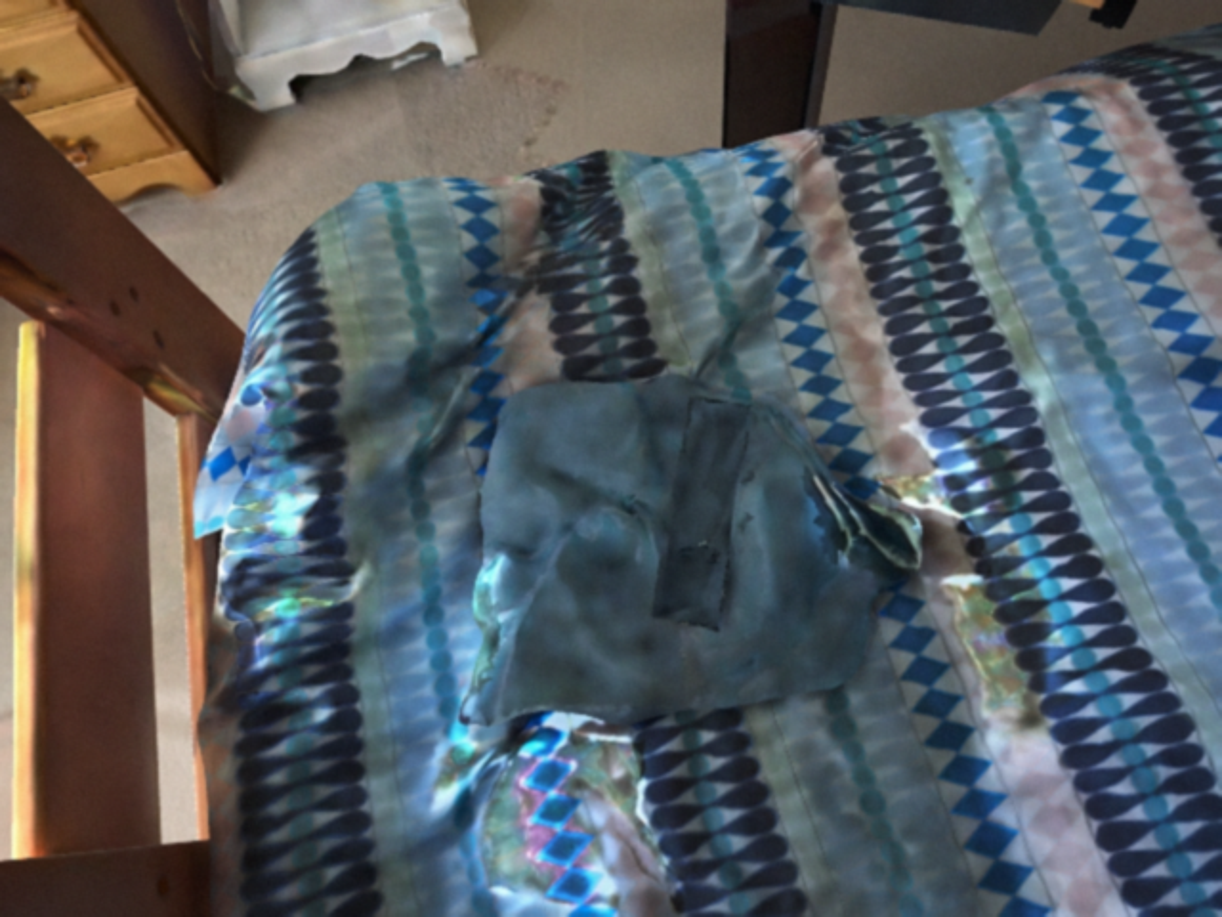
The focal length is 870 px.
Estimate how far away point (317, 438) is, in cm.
65.7
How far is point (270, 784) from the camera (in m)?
0.609
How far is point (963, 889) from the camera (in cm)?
61.1
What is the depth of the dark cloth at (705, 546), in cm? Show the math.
Actual span ≈ 34.1 cm
Edges: (483, 552), (920, 541)
Span in pixels = √((920 − 483)² + (552 − 541)²) = 437 px
Depth = focal length × actual span ÷ span in pixels = 870 × 34.1 ÷ 437 = 67.9 cm
